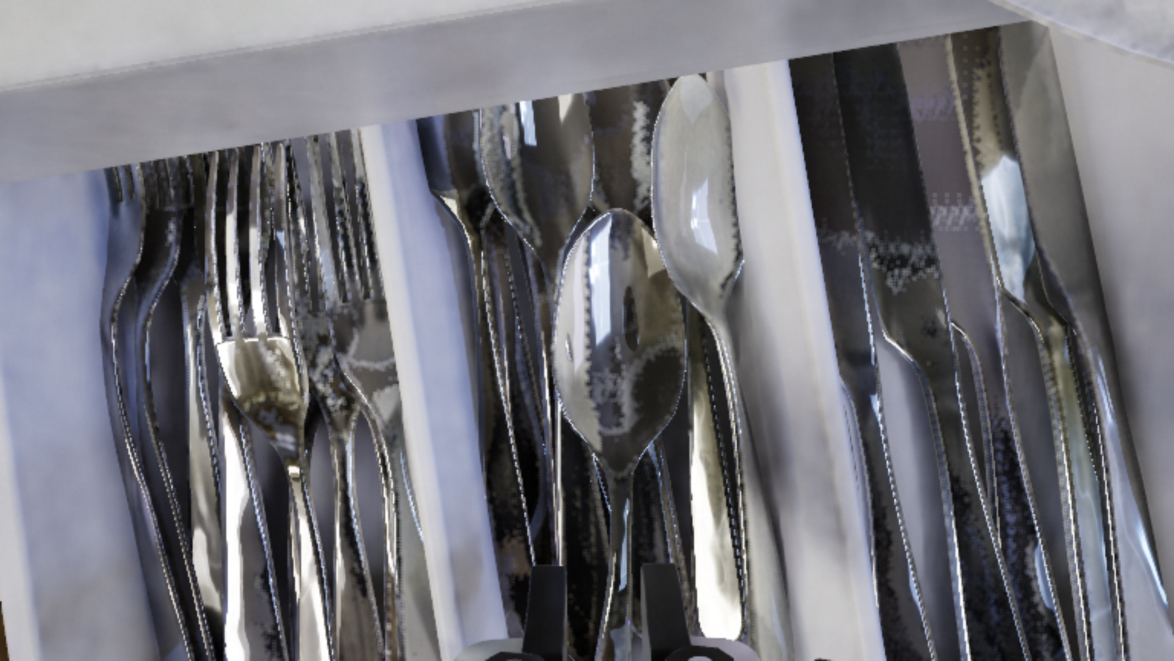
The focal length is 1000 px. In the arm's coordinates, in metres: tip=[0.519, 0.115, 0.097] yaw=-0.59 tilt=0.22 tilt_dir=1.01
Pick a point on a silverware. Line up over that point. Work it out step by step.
Silverware: at (951, 164)
Spot straight below the gripper: (600, 559)
Error right in the image ≈ 0.094 m
Error up in the image ≈ 0.105 m
Image right, in the arm's axes = (cos(yaw), sin(yaw)) = (cos(-0.59), sin(-0.59)) = (0.831, -0.556)
Image up, in the arm's axes = (-sin(yaw), cos(yaw)) = (0.556, 0.831)
Move = error right × image right + error up × image up = 0.094 × (0.831, -0.556) + 0.105 × (0.556, 0.831) = (0.136, 0.035) m
Target = tip + move = (0.519, 0.115) + (0.136, 0.035) = (0.655, 0.150) m
Distance to move = √(0.136² + 0.035²) = 0.140 m
Lined up already (within 0.02 m)? 0.140 ≥ 0.02, so no
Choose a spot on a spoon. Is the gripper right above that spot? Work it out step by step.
Spoon: at (599, 384)
Spot straight below the gripper: (600, 559)
Error right in the image ≈ -0.001 m
Error up in the image ≈ 0.046 m
Image right, in the arm's axes = (cos(yaw), sin(yaw)) = (cos(-0.59), sin(-0.59)) = (0.831, -0.556)
Image up, in the arm's axes = (-sin(yaw), cos(yaw)) = (0.556, 0.831)
Move = error right × image right + error up × image up = -0.001 × (0.831, -0.556) + 0.046 × (0.556, 0.831) = (0.025, 0.039) m
Target = tip + move = (0.519, 0.115) + (0.025, 0.039) = (0.544, 0.154) m
Distance to move = √(0.025² + 0.039²) = 0.046 m
Lined up (within 0.02 m)? 0.046 ≥ 0.02, so no
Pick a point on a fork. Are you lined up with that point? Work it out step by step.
Fork: at (164, 595)
Spot straight below the gripper: (600, 559)
Error right in the image ≈ -0.114 m
Error up in the image ≈ -0.009 m
Image right, in the arm's axes = (cos(yaw), sin(yaw)) = (cos(-0.59), sin(-0.59)) = (0.831, -0.556)
Image up, in the arm's axes = (-sin(yaw), cos(yaw)) = (0.556, 0.831)
Move = error right × image right + error up × image up = -0.114 × (0.831, -0.556) + (-0.009) × (0.556, 0.831) = (-0.100, 0.056) m
Target = tip + move = (0.519, 0.115) + (-0.100, 0.056) = (0.419, 0.171) m
Distance to move = √((-0.100)² + 0.056²) = 0.115 m
Lined up (within 0.02 m)? 0.115 ≥ 0.02, so no
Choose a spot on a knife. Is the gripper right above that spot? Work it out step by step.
Knife: at (899, 184)
Spot straight below the gripper: (600, 559)
Error right in the image ≈ 0.079 m
Error up in the image ≈ 0.099 m
Image right, in the arm's axes = (cos(yaw), sin(yaw)) = (cos(-0.59), sin(-0.59)) = (0.831, -0.556)
Image up, in the arm's axes = (-sin(yaw), cos(yaw)) = (0.556, 0.831)
Move = error right × image right + error up × image up = 0.079 × (0.831, -0.556) + 0.099 × (0.556, 0.831) = (0.121, 0.038) m
Target = tip + move = (0.519, 0.115) + (0.121, 0.038) = (0.640, 0.153) m
Distance to move = √(0.121² + 0.038²) = 0.127 m
Lined up (within 0.02 m)? 0.127 ≥ 0.02, so no
